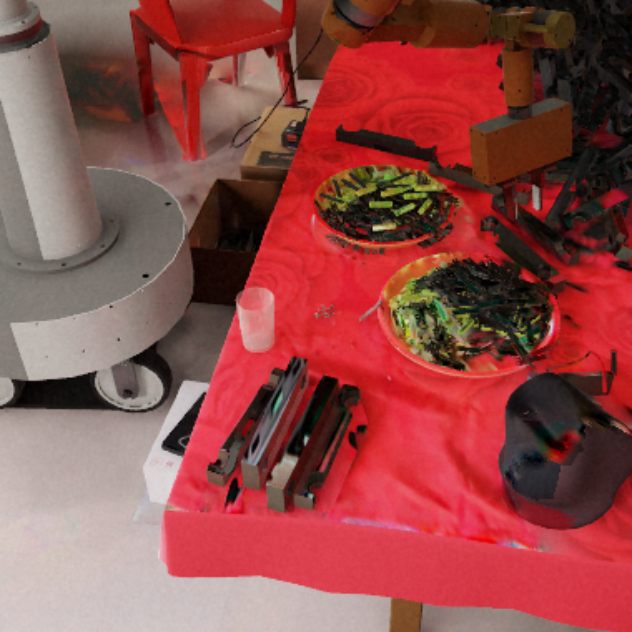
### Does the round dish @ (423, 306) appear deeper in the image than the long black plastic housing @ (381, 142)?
no

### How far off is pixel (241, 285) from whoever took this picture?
roughly 215 centimeters

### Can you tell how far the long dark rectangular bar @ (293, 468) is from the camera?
roughly 109 centimeters

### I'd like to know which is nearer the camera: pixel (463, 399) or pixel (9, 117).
pixel (463, 399)

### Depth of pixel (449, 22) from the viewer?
roughly 114 centimeters

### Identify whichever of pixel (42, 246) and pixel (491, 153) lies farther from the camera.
pixel (42, 246)

